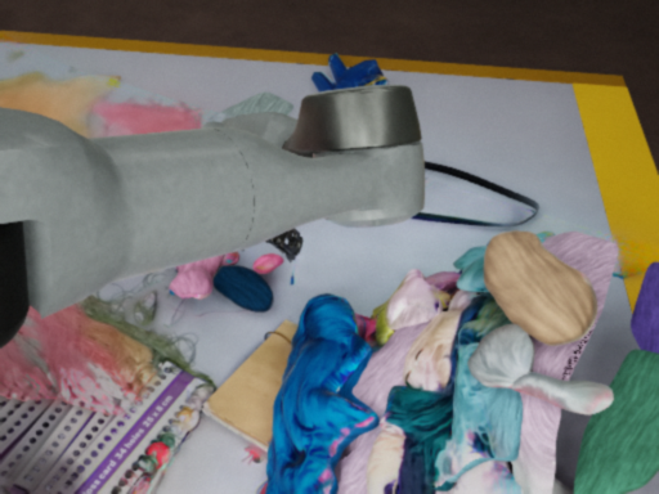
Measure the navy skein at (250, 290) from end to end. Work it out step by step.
Real size ≈ 11.1 cm
Endpoints: (216, 273), (274, 302)
Apparent size = √((274 - 216)² + (302 - 273)²) = 65 px
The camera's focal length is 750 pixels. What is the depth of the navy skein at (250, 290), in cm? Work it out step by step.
Depth = focal length · real size / apparent size = 750 · 11.1 / 65 = 128.1 cm
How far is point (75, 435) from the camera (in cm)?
101.8
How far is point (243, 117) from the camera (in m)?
0.816
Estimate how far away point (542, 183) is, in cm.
148.1
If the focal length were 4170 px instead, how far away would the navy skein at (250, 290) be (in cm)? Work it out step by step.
Depth = focal length · real size / apparent size = 4170 · 11.1 / 65 = 712.1 cm
